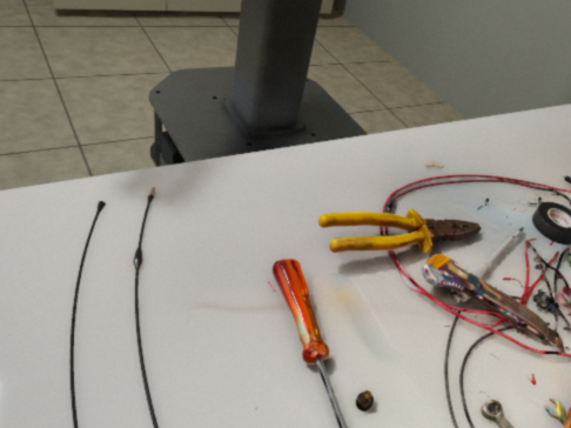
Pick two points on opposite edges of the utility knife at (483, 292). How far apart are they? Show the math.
Actual size ≈ 14.7 cm
Opposite edges: (425, 263), (547, 325)
Size in pixels = √((547 − 425)² + (325 − 263)²) = 137 px
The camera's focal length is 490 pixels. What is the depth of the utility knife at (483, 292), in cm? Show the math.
Distance from the camera = focal length × actual size ÷ size in pixels = 490 × 14.7 ÷ 137 = 52.6 cm
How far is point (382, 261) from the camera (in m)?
0.555
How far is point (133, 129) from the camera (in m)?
1.796
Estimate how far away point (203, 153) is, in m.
1.149
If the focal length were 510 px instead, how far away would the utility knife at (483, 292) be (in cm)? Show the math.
Distance from the camera = focal length × actual size ÷ size in pixels = 510 × 14.7 ÷ 137 = 54.7 cm
